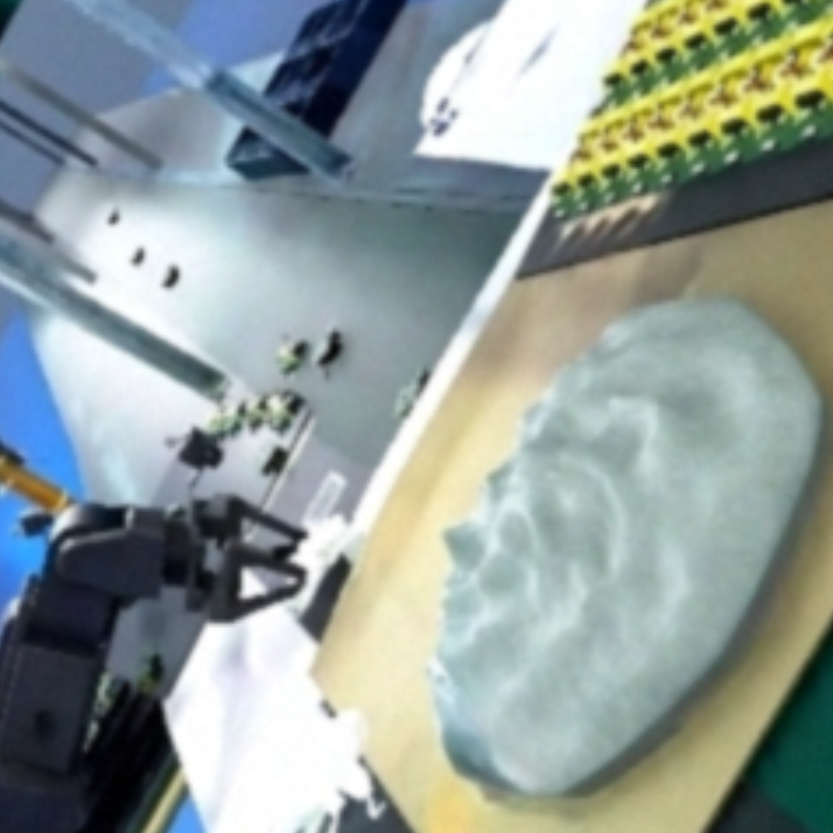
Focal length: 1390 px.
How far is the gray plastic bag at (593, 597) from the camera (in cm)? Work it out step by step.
Real size ≈ 29.0 cm
Opposite edges: (472, 780), (773, 329)
Size in pixels = √((773 − 472)² + (780 − 329)²) = 542 px
Distance = focal length × real size ÷ size in pixels = 1390 × 29.0 ÷ 542 = 74.4 cm
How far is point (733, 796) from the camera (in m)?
0.644
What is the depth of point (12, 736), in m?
1.127
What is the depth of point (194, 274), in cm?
249.1
